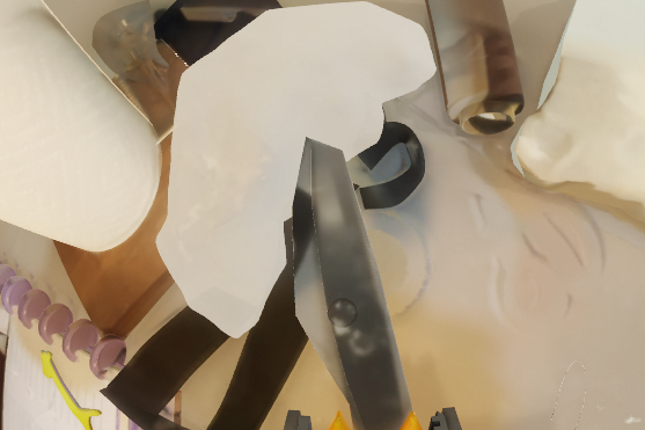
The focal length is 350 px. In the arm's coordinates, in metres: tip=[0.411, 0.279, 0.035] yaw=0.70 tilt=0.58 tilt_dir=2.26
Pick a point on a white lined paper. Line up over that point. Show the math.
White lined paper: pixel (50, 423)
Spot straight below the gripper: (364, 371)
Error right in the picture ≈ -0.211 m
Error up in the picture ≈ -0.071 m
Picture right, in the arm's axes = (cos(yaw), sin(yaw)) = (cos(0.70), sin(0.70)) = (0.765, 0.644)
Picture up, in the arm's axes = (-sin(yaw), cos(yaw)) = (-0.644, 0.765)
Move = error right · picture right + error up · picture up = -0.211 · (0.765, 0.644) + (-0.071) · (-0.644, 0.765) = (-0.116, -0.190) m
New position = tip + move = (0.411, 0.279) + (-0.116, -0.190) = (0.295, 0.089) m
Length of the move = √((-0.116)² + (-0.190)²) = 0.223 m
Lined up before moving (within 0.02 m)? 0.223 ≥ 0.02, so no
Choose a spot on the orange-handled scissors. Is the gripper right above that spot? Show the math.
Orange-handled scissors: pixel (329, 230)
Spot straight below the gripper: (364, 371)
Error right in the picture ≈ -0.012 m
Error up in the picture ≈ 0.060 m
Picture right, in the arm's axes = (cos(yaw), sin(yaw)) = (cos(0.70), sin(0.70)) = (0.765, 0.644)
Picture up, in the arm's axes = (-sin(yaw), cos(yaw)) = (-0.644, 0.765)
Move = error right · picture right + error up · picture up = -0.012 · (0.765, 0.644) + 0.060 · (-0.644, 0.765) = (-0.048, 0.038) m
New position = tip + move = (0.411, 0.279) + (-0.048, 0.038) = (0.363, 0.317) m
Length of the move = √((-0.048)² + 0.038²) = 0.061 m
Lined up (within 0.02 m)? 0.061 ≥ 0.02, so no
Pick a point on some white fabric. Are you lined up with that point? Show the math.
White fabric: pixel (215, 234)
Spot straight below the gripper: (364, 371)
Error right in the picture ≈ -0.070 m
Error up in the picture ≈ 0.067 m
Picture right, in the arm's axes = (cos(yaw), sin(yaw)) = (cos(0.70), sin(0.70)) = (0.765, 0.644)
Picture up, in the arm's axes = (-sin(yaw), cos(yaw)) = (-0.644, 0.765)
Move = error right · picture right + error up · picture up = -0.070 · (0.765, 0.644) + 0.067 · (-0.644, 0.765) = (-0.097, 0.006) m
New position = tip + move = (0.411, 0.279) + (-0.097, 0.006) = (0.314, 0.285) m
Length of the move = √((-0.097)² + 0.006²) = 0.097 m
Lined up (within 0.02 m)? 0.097 ≥ 0.02, so no
